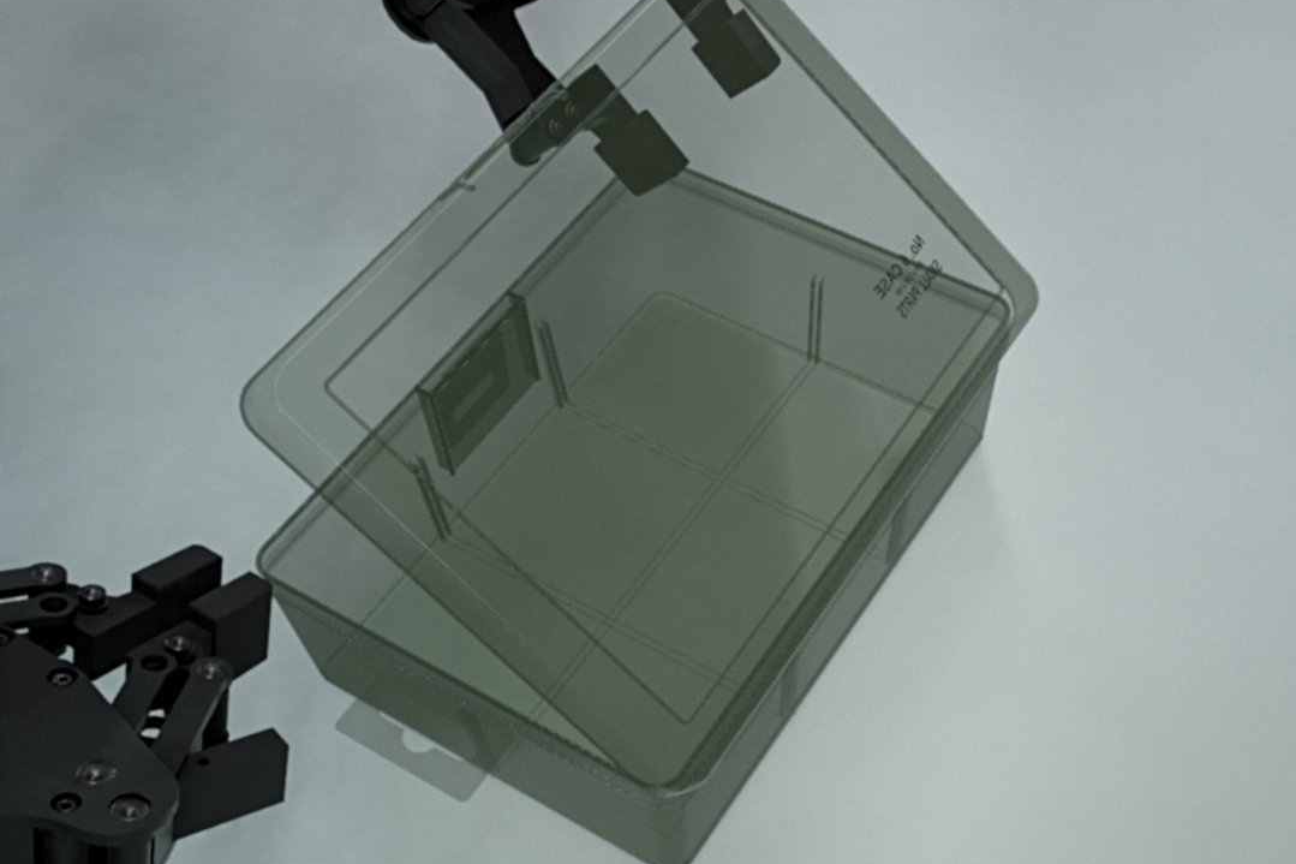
Prompt: the clear plastic box, width
In inches, please. No need to be exact. Number only.
Response: 7

Prompt: Looking at this photo, what's the depth of the clear plastic box? In inches, please. No need to be exact. Number only.
Response: 14

